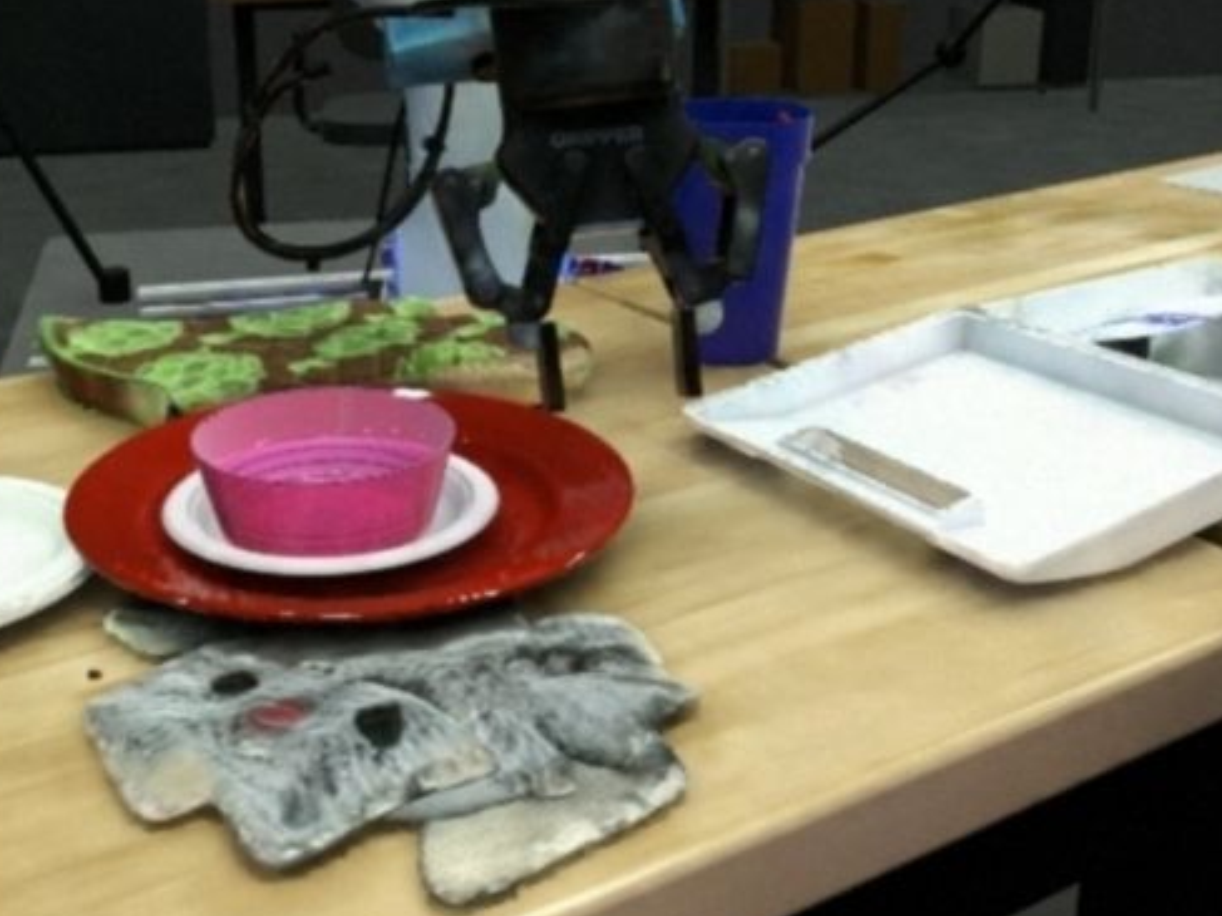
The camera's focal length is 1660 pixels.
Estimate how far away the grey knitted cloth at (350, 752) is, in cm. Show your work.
Real size ≈ 20.2 cm
Endpoints: (100, 756), (672, 749)
Size in pixels = √((672 − 100)² + (756 − 749)²) = 572 px
Depth = focal length × real size ÷ size in pixels = 1660 × 20.2 ÷ 572 = 58.6 cm
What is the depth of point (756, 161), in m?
0.672
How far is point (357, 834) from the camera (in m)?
0.548
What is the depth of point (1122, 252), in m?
1.229
